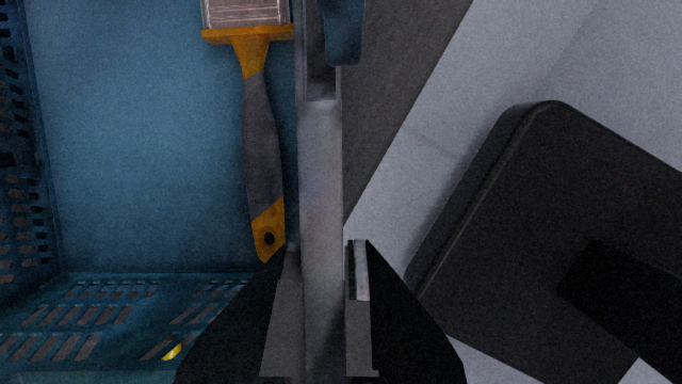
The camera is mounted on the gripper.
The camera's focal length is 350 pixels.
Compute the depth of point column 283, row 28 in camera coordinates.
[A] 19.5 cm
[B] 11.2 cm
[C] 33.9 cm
A
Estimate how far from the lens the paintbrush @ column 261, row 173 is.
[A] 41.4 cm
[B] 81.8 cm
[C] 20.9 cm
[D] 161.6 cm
C
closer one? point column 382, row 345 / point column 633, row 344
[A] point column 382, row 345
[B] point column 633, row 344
A
